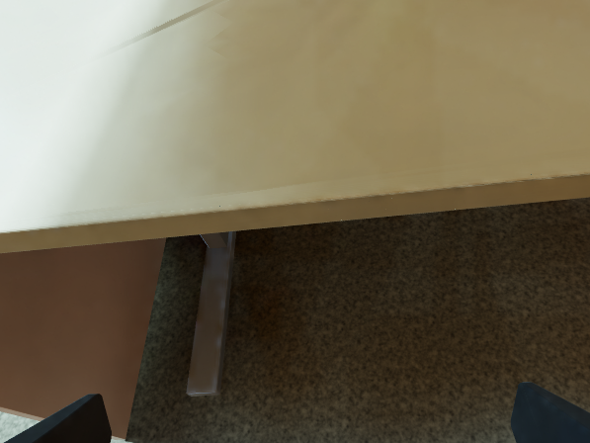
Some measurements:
The point at (x=159, y=118) lies at roughly 31 centimeters from the camera.
In the real scene, the point at (x=370, y=224) and the point at (x=207, y=123) are separated by 82 centimeters, point to point.
Checking the point at (x=4, y=306) against the point at (x=526, y=80), the farther from the camera turns out to be the point at (x=4, y=306).
The point at (x=370, y=224) sits deeper in the scene than the point at (x=527, y=101), by 82 centimeters.
Looking through the camera, the point at (x=207, y=123) is about 29 centimeters away.
The distance from the point at (x=538, y=111) to the point at (x=526, y=80) is 3 centimeters.
Looking through the camera, the point at (x=538, y=111) is about 25 centimeters away.
